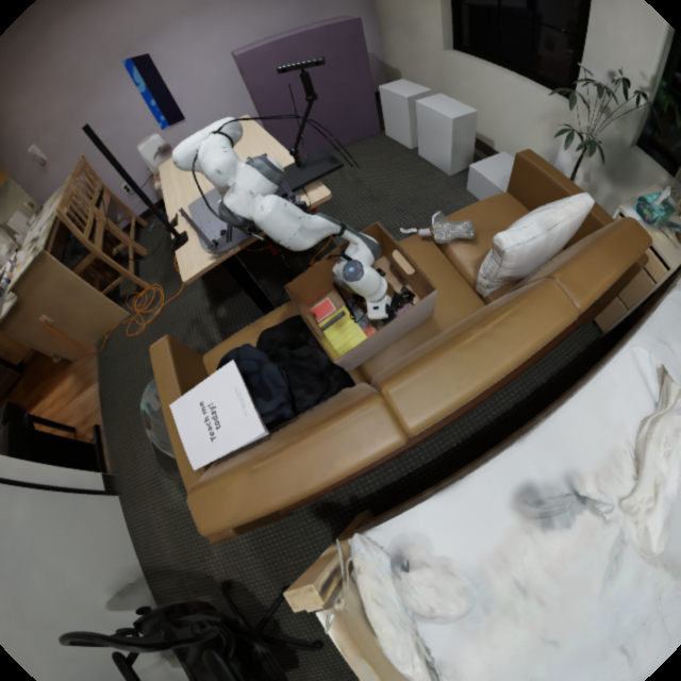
Operator: Tell me the distance between the camera and the office chair at (218, 658).
A) 54.4 cm
B) 26.4 cm
Robot: A) 54.4 cm
Operator: distance from the white pillow at (548, 235) to the potted plant at (584, 144)?
A) 84.5 cm
B) 46.7 cm
Robot: A) 84.5 cm
Operator: depth check: the potted plant at (584, 144) vs the white pillow at (548, 235), which is farther
A) the white pillow
B) the potted plant
Robot: B) the potted plant
Operator: Would the white sign at (203, 426) be more than 200 cm from the camera in this shot?
A) Yes
B) No
Robot: B) No
Operator: Please compute the straight-line distance between the office chair at (218, 658) and the surface at (648, 359).
A) 91.4 cm
B) 163.8 cm
Robot: B) 163.8 cm
Operator: Estimate the camera's range to the surface at (351, 343).
A) 116.4 cm
B) 53.6 cm
Robot: A) 116.4 cm
Operator: Camera distance of the white blanket at (649, 447)?
A) 246.2 cm
B) 118.3 cm
C) 56.9 cm
Robot: C) 56.9 cm
